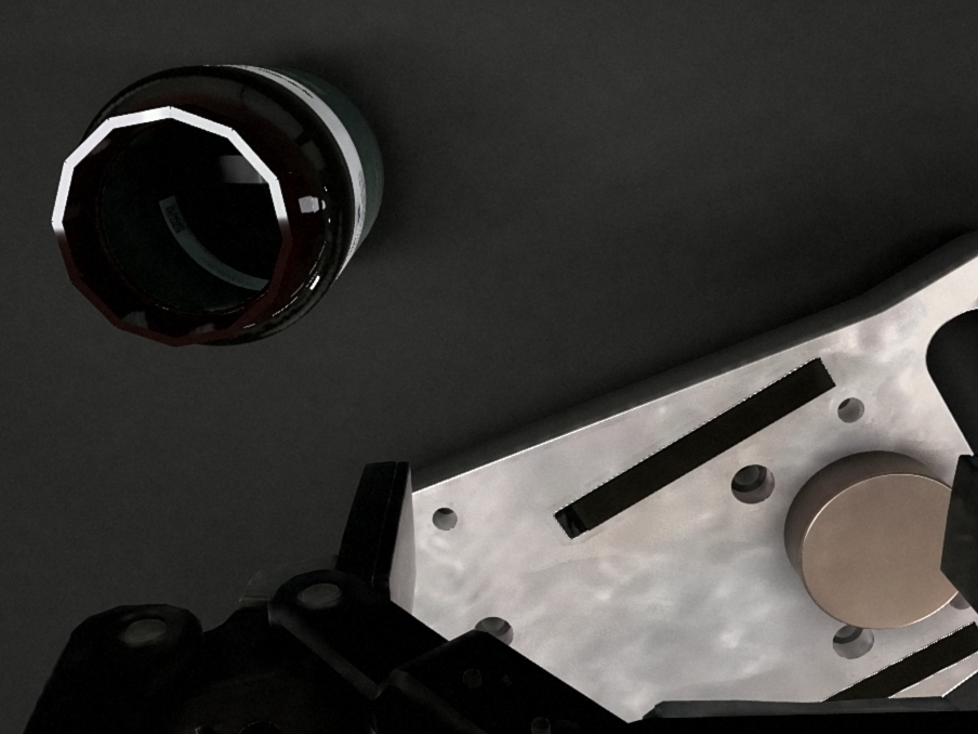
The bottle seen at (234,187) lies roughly 18.9 centimetres from the fingertips.
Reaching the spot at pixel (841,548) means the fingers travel 8.1 centimetres to the right, 7.5 centimetres down and 11.2 centimetres forward.
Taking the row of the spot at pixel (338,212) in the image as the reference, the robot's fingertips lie below it.
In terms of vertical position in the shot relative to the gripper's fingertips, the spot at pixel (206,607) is further down.
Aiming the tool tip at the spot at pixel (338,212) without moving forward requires 6.3 centimetres to the left and 3.6 centimetres up.
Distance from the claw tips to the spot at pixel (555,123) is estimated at 16.2 centimetres.
